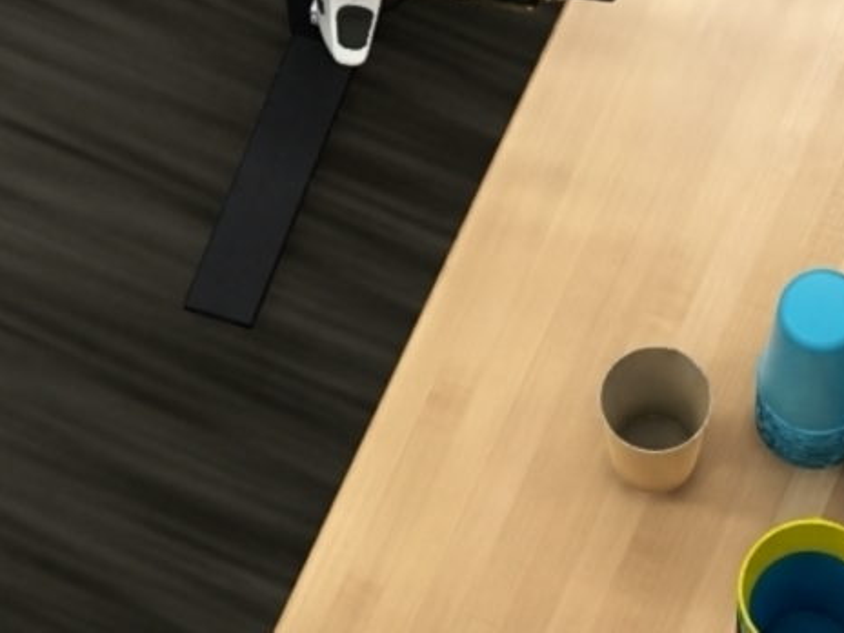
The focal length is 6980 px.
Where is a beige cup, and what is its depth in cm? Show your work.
Pixel: (655, 419)
Opposite edges: (602, 419), (709, 419)
Apparent span = 709 - 602 = 107 px
Actual span ≈ 6.9 cm
Distance from the camera = focal length × actual span / apparent span = 6980 × 6.9 / 107 = 450.1 cm
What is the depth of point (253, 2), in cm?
573.2
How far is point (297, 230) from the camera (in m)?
5.659
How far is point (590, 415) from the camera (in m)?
4.517
